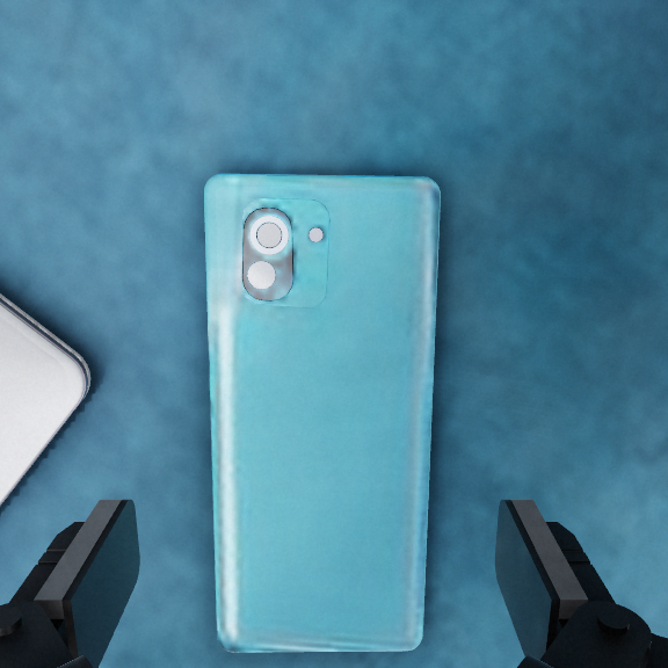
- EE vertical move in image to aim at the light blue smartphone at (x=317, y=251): Up
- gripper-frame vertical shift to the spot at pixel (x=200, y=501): 3.2 centimeters down
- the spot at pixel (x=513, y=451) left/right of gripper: Right
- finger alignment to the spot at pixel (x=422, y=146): 3.3 centimeters to the right, 8.7 centimeters up
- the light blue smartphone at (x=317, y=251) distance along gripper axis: 6.5 centimeters
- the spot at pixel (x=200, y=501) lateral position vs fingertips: 4.3 centimeters to the left
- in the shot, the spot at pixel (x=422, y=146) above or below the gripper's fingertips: Above
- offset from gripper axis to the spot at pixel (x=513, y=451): 6.6 centimeters to the right, 1.4 centimeters down
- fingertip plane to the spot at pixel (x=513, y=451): 6.4 centimeters
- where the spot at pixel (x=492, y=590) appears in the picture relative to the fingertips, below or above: Below
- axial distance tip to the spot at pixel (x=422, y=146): 7.9 centimeters
